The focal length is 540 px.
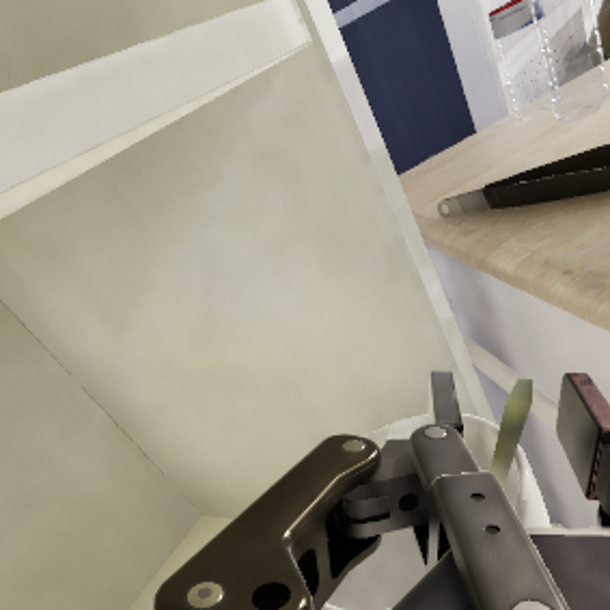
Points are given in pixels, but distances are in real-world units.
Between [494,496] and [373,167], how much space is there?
12.3cm

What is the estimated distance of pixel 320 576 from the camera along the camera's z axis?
3.84 inches

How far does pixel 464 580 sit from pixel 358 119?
0.145 m

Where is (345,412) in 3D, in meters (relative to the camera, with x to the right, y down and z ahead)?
(0.023, 0.055, 0.259)

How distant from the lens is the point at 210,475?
38.0 cm

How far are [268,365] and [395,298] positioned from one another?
9.0cm

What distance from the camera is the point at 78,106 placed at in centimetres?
11.7

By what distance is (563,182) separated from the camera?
0.436 metres

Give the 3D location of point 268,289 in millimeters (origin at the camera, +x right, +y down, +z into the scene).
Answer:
(-12, -3, 240)

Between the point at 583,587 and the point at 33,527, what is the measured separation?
36.5 cm

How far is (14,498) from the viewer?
0.348 metres

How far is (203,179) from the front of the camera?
0.226 meters

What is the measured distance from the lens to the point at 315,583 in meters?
0.098

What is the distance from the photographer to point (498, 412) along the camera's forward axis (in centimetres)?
73.9

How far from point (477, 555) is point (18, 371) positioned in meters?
0.357

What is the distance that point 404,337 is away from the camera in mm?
213

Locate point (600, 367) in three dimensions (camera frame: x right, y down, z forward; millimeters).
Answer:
(232, 49, 383)
